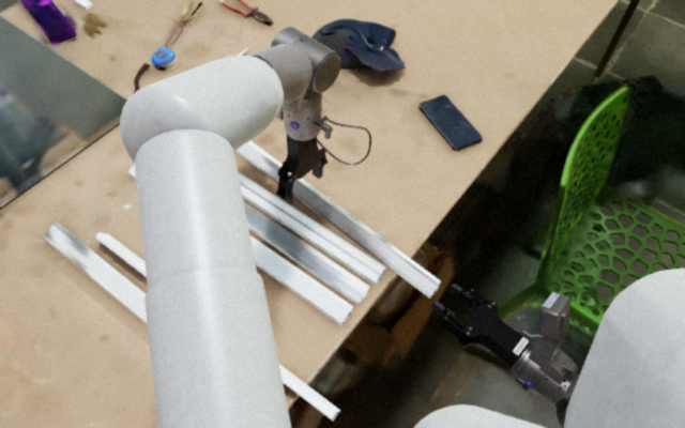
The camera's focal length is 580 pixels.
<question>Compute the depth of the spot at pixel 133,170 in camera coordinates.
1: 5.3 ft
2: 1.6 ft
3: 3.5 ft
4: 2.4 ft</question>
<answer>3</answer>
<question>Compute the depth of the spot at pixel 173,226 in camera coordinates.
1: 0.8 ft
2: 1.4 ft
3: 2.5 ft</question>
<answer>2</answer>
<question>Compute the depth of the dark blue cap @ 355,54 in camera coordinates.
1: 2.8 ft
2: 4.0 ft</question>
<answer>2</answer>
